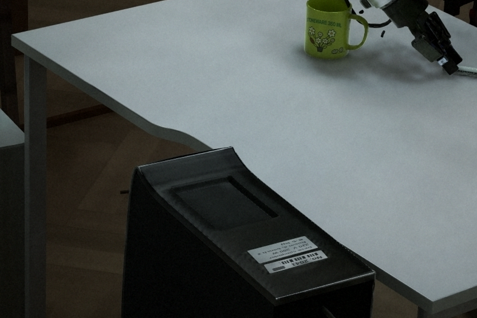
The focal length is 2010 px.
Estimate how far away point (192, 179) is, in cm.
305.3
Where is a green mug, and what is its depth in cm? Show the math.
Pixel: (331, 29)
Opposite edges: (305, 26), (368, 29)
Size in pixels = √((368 - 305)² + (29 - 26)²) = 63 px
Physical size ≈ 11.9 cm
Depth = focal length · physical size / size in pixels = 2010 · 11.9 / 63 = 379.7 cm
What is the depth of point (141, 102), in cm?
354.2
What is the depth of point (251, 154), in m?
3.371
